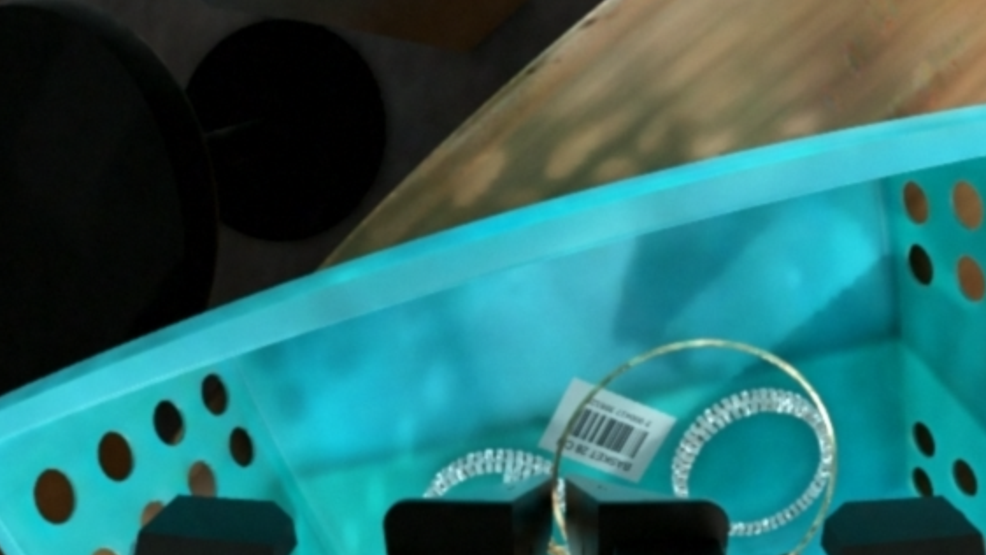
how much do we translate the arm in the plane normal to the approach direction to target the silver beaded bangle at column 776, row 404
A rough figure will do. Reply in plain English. Aiming the tool tip at the silver beaded bangle at column 776, row 404 without moving forward requires 8 cm to the right and 2 cm up.
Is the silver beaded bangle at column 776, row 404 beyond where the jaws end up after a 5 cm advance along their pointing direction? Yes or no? no
